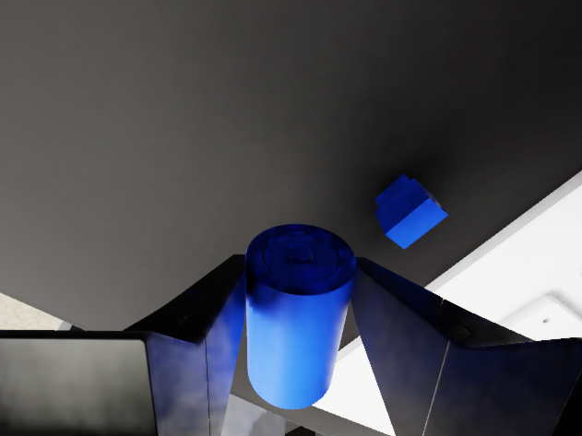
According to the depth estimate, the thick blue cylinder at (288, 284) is 3.7 inches from the camera.
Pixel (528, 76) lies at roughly 5.3 inches from the camera.
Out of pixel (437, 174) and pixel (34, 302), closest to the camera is pixel (437, 174).
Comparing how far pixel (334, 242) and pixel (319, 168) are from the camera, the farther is pixel (319, 168).
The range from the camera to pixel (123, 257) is 6.6 inches.
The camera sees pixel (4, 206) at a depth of 5.8 inches.
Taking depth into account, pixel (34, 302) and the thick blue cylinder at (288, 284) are 6.6 inches apart.
